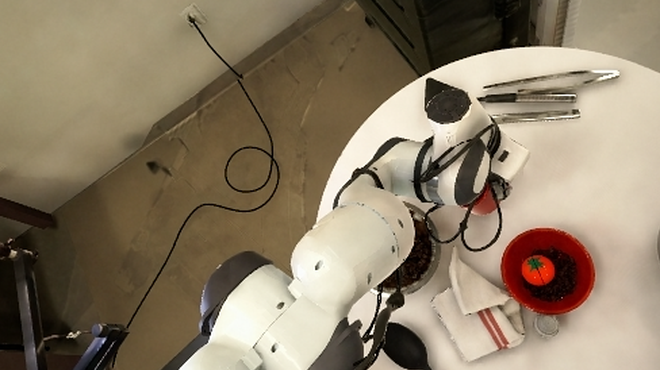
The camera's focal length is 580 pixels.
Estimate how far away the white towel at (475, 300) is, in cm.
115.1
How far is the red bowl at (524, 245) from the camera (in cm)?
109.3
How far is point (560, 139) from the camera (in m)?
1.222
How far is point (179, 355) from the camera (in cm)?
122.8
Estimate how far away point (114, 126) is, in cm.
229.0
